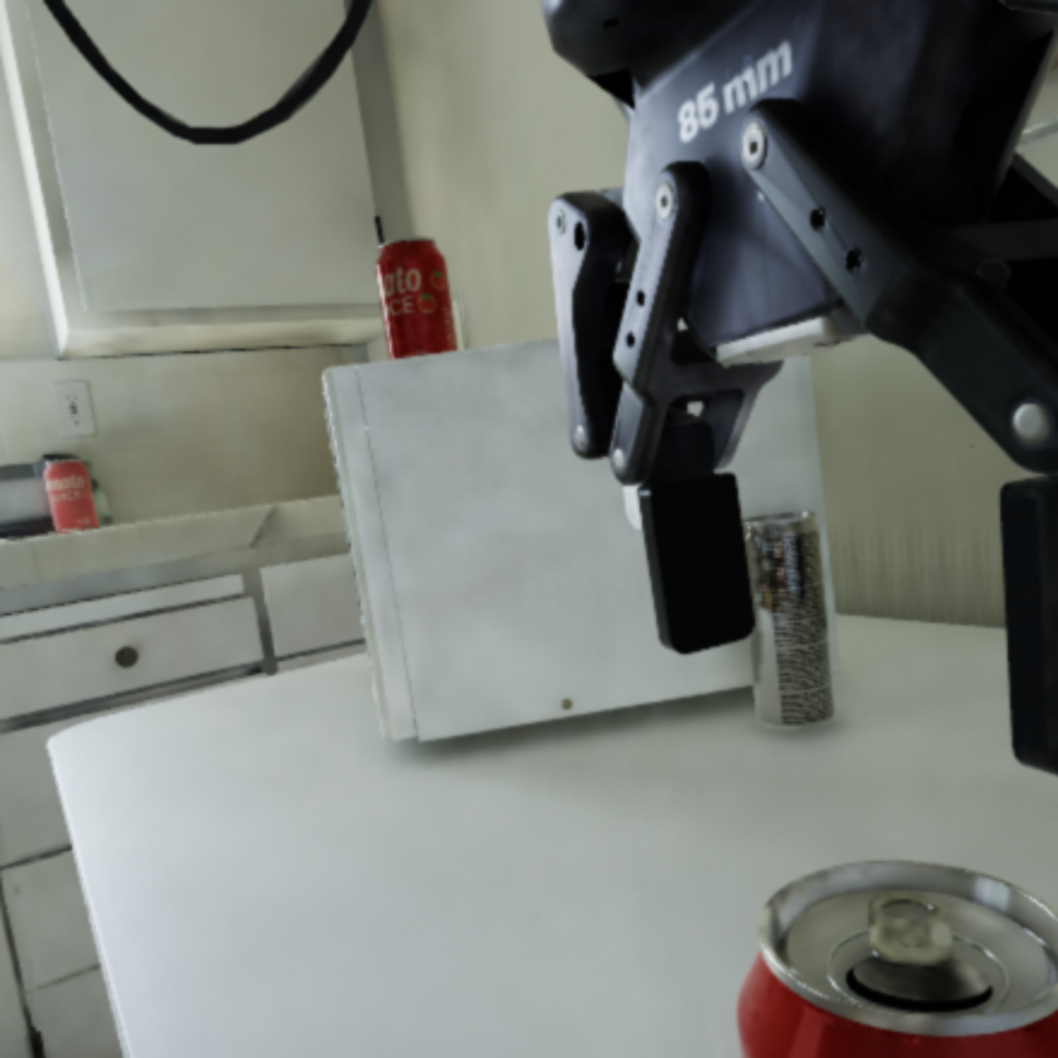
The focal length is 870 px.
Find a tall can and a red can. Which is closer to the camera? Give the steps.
Tall can: at (797, 660), depth: about 62.1 cm
Red can: at (414, 258), depth: about 77.4 cm
Comparison: 62.1 < 77.4
Closer: tall can
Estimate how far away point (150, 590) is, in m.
1.37
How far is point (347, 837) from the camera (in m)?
0.55
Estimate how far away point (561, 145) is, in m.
1.32
